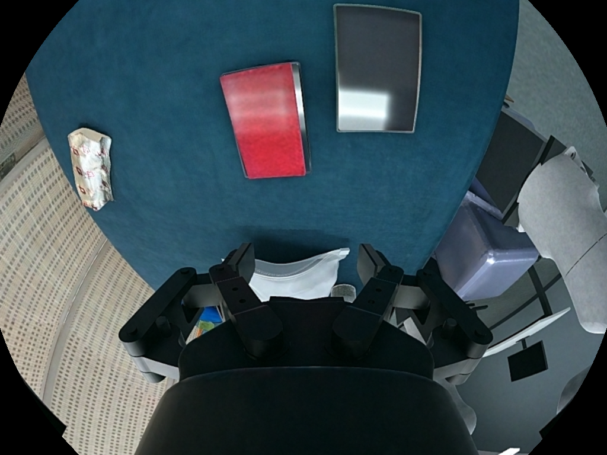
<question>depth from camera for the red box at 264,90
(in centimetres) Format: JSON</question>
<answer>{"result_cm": 16.9}</answer>
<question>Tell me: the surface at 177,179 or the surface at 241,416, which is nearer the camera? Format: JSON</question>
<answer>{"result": "surface at 241,416"}</answer>
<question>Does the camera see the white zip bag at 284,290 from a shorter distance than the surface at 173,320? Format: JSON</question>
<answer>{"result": false}</answer>
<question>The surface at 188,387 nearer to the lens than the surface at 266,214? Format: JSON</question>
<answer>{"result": true}</answer>
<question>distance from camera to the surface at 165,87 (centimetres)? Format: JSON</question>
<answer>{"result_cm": 16.8}</answer>
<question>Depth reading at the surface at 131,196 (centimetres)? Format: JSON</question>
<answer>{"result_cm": 28.7}</answer>
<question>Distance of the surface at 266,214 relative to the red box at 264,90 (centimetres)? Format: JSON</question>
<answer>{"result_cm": 16.5}</answer>
